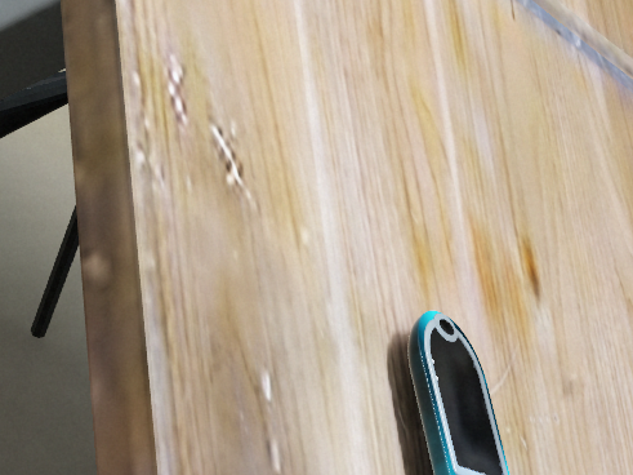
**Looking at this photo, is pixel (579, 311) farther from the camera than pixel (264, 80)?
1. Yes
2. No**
1

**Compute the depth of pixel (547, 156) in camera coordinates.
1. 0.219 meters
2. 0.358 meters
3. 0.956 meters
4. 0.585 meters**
3

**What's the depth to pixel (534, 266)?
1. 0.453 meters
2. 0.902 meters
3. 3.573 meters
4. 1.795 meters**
2

